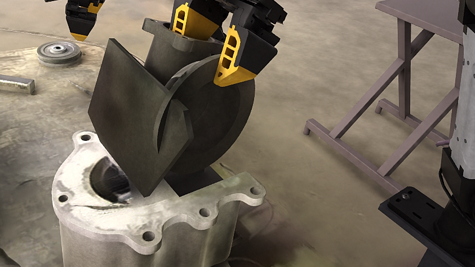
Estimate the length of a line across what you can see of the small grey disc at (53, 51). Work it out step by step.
Real size ≈ 9.8 cm
Endpoints: (36, 51), (80, 51)
Apparent size = 80 - 36 = 44 px
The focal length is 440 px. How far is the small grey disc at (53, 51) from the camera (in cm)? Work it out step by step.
Distance from the camera = focal length × real size / apparent size = 440 × 9.8 / 44 = 98.0 cm
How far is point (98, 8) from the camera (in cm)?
103.2
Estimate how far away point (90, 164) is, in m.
0.53
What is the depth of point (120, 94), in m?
0.48
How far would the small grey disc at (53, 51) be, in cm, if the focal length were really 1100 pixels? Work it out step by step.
Distance from the camera = focal length × real size / apparent size = 1100 × 9.8 / 44 = 245.0 cm
